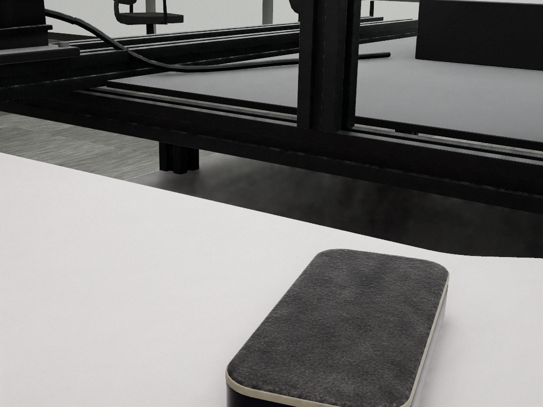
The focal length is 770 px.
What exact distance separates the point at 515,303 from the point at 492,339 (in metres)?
0.035

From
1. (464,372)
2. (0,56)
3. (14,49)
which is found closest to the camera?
(464,372)

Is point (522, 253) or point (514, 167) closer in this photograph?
point (514, 167)

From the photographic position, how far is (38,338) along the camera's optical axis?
262 mm

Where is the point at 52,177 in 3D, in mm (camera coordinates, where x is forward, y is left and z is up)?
(457, 130, 16)

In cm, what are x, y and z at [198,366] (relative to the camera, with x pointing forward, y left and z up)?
(24.6, 2.3, -5.2)

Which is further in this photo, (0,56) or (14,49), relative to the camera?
(14,49)

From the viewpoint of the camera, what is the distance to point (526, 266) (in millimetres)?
335

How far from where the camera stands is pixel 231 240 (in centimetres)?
35.9

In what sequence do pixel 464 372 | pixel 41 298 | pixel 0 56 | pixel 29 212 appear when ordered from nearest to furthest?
pixel 464 372 → pixel 41 298 → pixel 29 212 → pixel 0 56

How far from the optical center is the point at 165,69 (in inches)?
28.60

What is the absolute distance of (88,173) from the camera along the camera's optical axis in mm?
466

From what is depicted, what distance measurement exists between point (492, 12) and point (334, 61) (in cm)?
40.2

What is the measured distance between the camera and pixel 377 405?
0.630 feet

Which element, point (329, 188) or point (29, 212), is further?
point (329, 188)

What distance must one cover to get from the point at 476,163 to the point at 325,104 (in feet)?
0.356

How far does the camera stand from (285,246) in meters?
0.352

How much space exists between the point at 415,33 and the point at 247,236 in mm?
934

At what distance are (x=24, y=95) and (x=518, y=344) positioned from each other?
0.478 metres

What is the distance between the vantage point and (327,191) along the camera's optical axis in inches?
29.33

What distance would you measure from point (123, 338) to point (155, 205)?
15.2 centimetres

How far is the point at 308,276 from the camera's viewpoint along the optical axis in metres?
0.270

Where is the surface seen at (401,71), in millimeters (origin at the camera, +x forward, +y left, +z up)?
(790, -134, 136)
